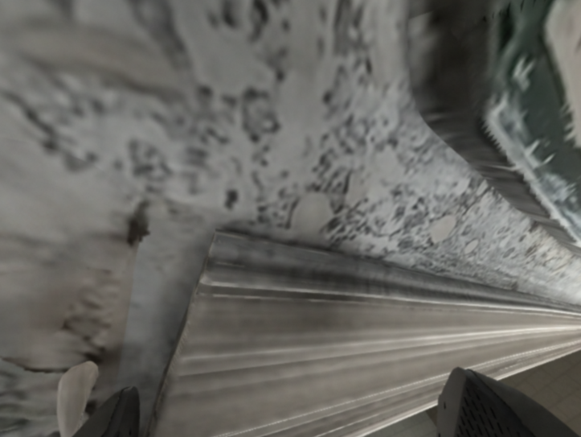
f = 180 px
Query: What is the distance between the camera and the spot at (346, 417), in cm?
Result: 11.3
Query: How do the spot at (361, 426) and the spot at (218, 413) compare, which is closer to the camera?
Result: spot at (218, 413)
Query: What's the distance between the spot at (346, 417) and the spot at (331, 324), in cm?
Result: 8.2
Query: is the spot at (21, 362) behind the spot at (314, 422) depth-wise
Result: no
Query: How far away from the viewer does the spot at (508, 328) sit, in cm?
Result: 19.5
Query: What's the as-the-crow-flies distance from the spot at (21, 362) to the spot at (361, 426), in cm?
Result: 17.7
